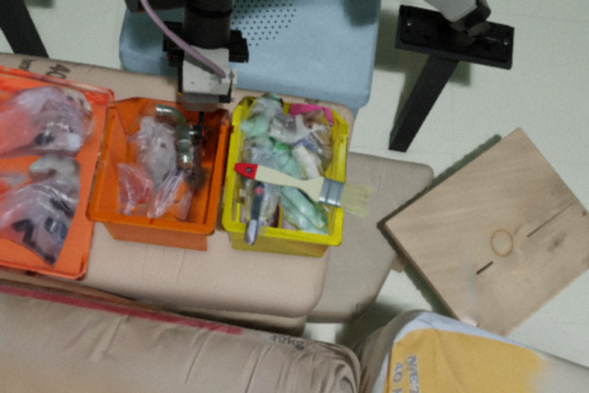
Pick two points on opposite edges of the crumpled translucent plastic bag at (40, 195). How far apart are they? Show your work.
True size ≈ 14.2 cm
Endpoints: (22, 246), (56, 154)
Size in pixels = √((56 - 22)² + (246 - 154)²) = 98 px
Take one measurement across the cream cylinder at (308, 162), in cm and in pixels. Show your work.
True size ≈ 5.0 cm
Endpoints: (299, 145), (316, 176)
Size in pixels = √((316 - 299)² + (176 - 145)²) = 35 px
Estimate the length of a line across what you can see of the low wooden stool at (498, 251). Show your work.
True size ≈ 30.7 cm
Endpoints: (442, 181), (542, 306)
Size in pixels = √((542 - 442)² + (306 - 181)²) = 160 px
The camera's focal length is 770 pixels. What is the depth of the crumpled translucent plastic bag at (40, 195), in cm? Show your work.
Distance = focal length × true size / size in pixels = 770 × 14.2 / 98 = 111.6 cm
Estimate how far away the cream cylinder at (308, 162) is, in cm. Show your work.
Distance = focal length × true size / size in pixels = 770 × 5.0 / 35 = 110.0 cm
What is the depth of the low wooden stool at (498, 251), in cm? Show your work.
Distance = focal length × true size / size in pixels = 770 × 30.7 / 160 = 147.7 cm
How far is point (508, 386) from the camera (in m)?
0.994
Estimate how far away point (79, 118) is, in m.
1.115
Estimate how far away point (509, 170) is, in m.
1.534
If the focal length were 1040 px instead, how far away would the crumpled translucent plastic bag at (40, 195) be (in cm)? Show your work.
Distance = focal length × true size / size in pixels = 1040 × 14.2 / 98 = 150.7 cm
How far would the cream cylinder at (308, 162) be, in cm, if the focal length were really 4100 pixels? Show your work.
Distance = focal length × true size / size in pixels = 4100 × 5.0 / 35 = 585.7 cm
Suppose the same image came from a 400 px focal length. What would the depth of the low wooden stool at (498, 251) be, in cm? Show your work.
Distance = focal length × true size / size in pixels = 400 × 30.7 / 160 = 76.8 cm
